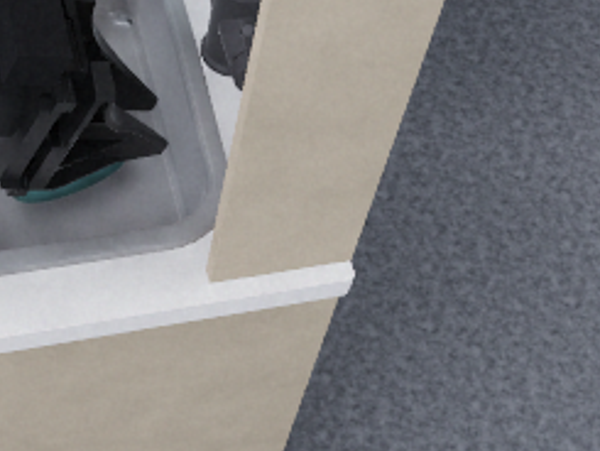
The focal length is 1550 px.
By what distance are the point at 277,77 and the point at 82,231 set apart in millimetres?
265

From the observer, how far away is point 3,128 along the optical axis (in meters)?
0.766

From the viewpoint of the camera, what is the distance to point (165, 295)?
820mm

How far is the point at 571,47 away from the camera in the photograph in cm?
180.2

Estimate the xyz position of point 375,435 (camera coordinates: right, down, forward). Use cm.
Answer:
(7.4, 20.3, 150.5)

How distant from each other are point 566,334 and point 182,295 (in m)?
0.849

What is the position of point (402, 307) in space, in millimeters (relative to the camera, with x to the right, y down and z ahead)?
(105, 84, 1584)

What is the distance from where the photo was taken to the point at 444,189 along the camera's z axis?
166.9 centimetres

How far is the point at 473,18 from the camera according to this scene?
5.912ft

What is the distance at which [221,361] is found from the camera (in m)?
0.914

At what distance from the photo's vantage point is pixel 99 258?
82.3 cm

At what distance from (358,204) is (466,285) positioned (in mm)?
829

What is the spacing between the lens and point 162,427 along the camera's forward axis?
975 millimetres

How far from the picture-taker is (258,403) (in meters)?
0.982

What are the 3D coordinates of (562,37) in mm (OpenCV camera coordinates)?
(306, -219, 1807)
